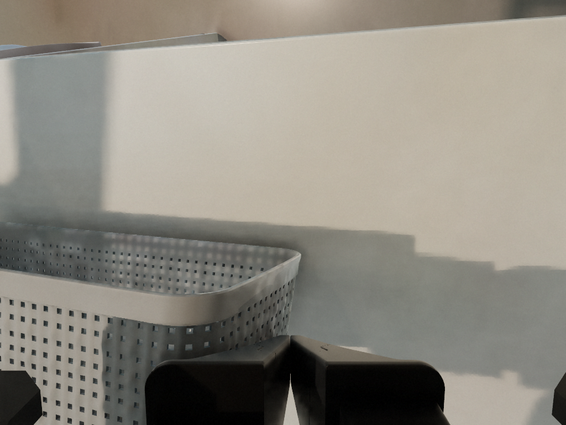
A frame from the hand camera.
1. Is the gripper pointing at the point at (476, 288) tightly enough, meaning within 5 centimeters? Return a boolean.
False
2. From the wrist camera view, how far is the point at (424, 225) from the fingertips in centimetres?
7.9
3. gripper pushed 3 centimeters where it points... still short of the point at (464, 195)? Return a boolean.
False
4. how far should the hand go to the side and up or down to be in front of the point at (464, 195)
Report lengths in centimetres.
7.3 to the right; 6.0 up
